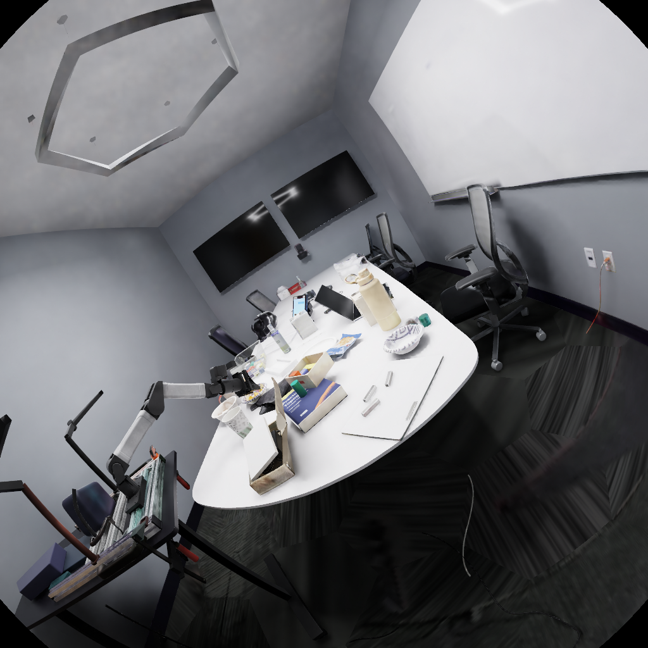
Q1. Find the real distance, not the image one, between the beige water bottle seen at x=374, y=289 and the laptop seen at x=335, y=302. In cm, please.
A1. About 51.9 cm.

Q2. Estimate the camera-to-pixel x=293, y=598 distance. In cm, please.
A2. About 89.3 cm.

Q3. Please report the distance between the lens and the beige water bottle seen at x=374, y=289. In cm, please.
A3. About 109.7 cm.

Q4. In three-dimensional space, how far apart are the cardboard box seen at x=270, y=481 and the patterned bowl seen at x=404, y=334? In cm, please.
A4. About 65.3 cm.

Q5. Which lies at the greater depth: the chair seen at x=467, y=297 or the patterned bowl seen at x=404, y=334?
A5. The chair.

